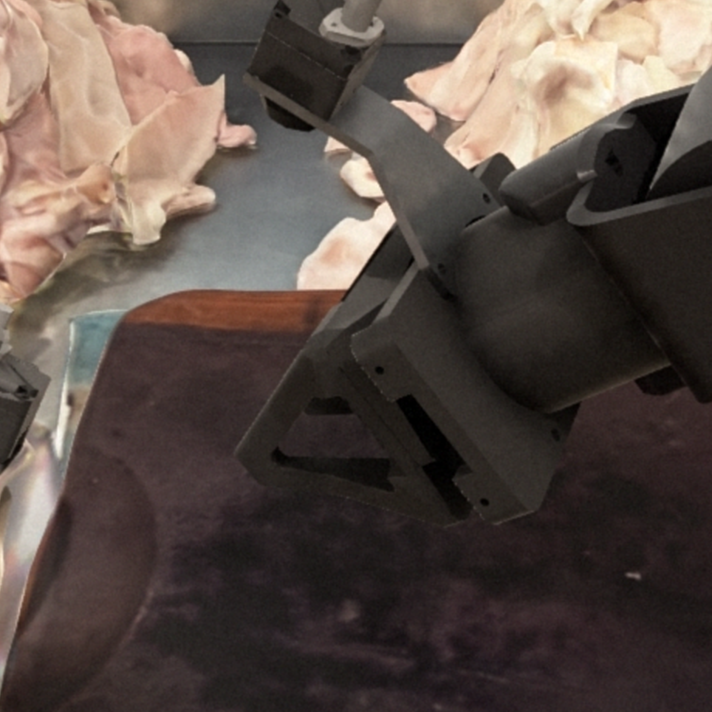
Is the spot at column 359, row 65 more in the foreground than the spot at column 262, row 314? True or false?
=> true
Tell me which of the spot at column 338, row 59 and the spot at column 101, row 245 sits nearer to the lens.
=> the spot at column 338, row 59
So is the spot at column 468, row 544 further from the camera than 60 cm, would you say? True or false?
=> false
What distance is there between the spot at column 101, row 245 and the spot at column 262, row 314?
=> 14.7 cm
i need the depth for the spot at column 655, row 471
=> 48.4 cm
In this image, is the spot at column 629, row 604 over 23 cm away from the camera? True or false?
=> true
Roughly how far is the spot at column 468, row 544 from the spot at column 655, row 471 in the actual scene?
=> 8.6 cm
